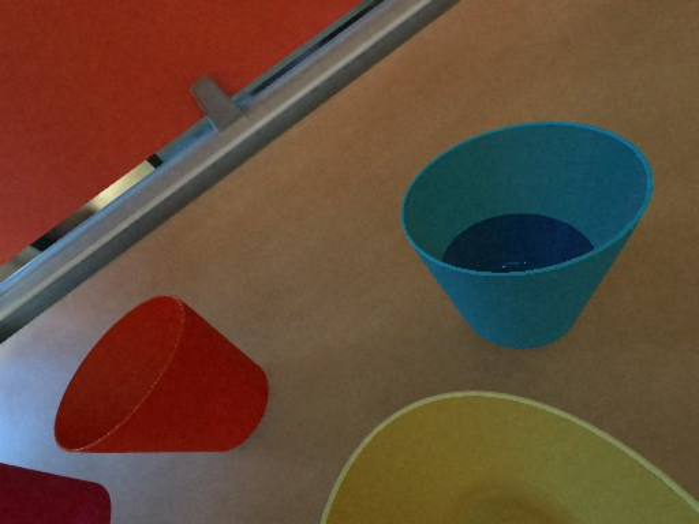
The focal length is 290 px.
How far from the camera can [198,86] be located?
1.521ft

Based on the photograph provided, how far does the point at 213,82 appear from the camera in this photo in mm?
468

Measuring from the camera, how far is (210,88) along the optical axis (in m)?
0.47

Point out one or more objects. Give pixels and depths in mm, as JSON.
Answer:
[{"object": "red plastic cup", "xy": [161, 404], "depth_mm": 128}, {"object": "blue plastic cup", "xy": [531, 258], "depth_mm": 135}]

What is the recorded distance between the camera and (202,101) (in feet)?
1.55

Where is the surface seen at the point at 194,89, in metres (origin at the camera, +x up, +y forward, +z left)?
(0.272, 0.463, 0.244)

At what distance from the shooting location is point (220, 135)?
1.632 ft

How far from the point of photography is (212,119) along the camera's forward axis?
488 millimetres

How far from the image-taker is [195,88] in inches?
18.24

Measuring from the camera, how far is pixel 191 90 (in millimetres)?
463
